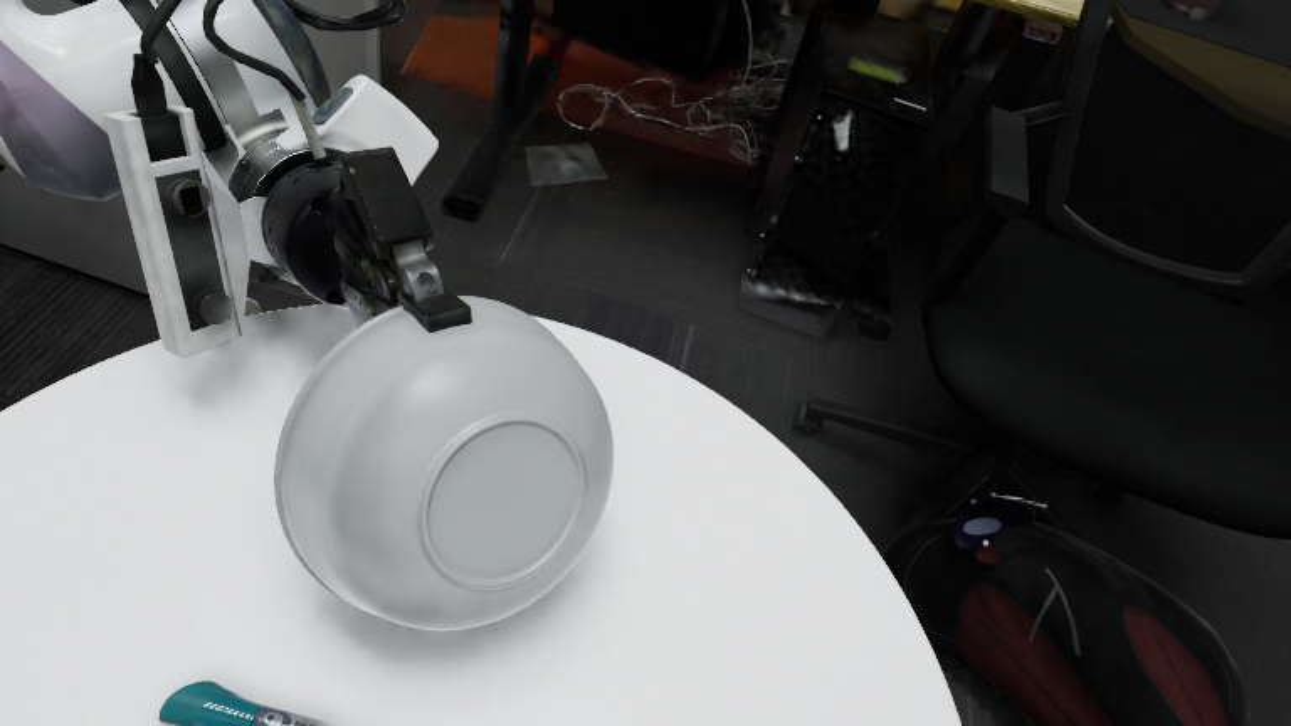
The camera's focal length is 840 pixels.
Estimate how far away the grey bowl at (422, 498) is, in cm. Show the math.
Actual size ≈ 15.5 cm
Edge pixels: (324, 586), (564, 346)
Size in the image = √((564 − 324)² + (586 − 346)²) = 339 px
Distance = focal length × actual size ÷ size in the image = 840 × 15.5 ÷ 339 = 38.4 cm
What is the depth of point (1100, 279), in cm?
123.2
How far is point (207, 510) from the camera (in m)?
0.465
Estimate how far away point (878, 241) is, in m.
2.028
